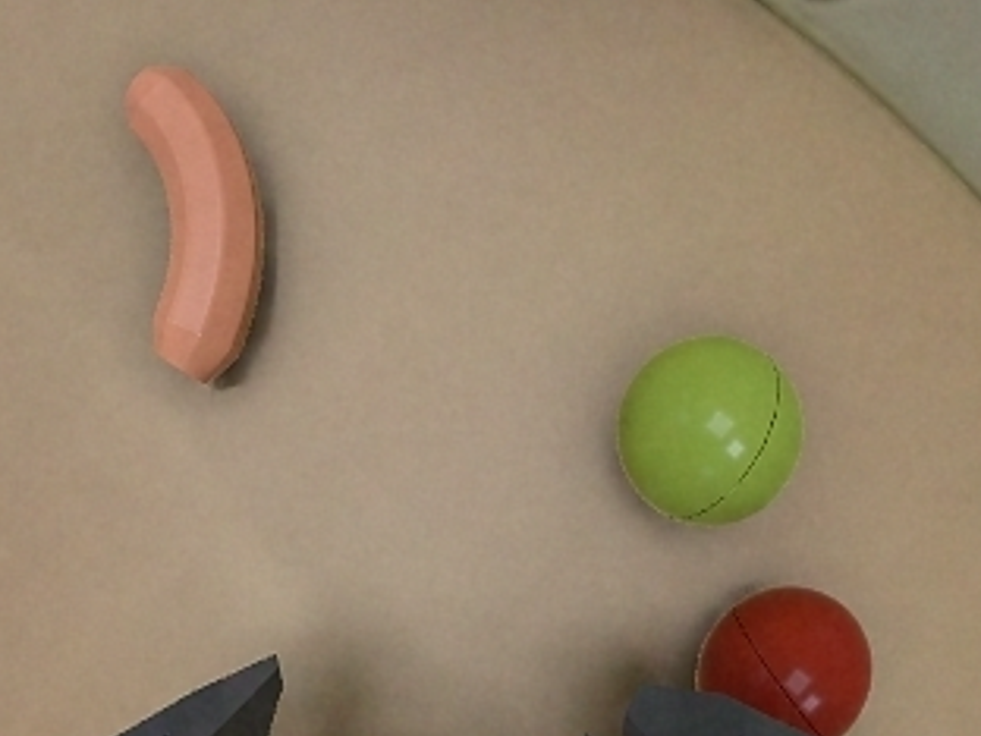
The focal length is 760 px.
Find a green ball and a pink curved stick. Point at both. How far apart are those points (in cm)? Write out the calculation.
Green ball: pixel (683, 429), depth ≈ 11.5 cm
Pink curved stick: pixel (209, 344), depth ≈ 13.3 cm
Difference across the image ≈ 8.2 cm
Depth difference = 13.3 - 11.5 = 1.8 cm
Total distance = sqrt(difference across the image^2 + depth difference^2) = sqrt(8.2^2 + 1.8^2) = 8.4 cm
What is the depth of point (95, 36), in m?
0.16
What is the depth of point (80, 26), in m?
0.16
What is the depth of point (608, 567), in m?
0.14
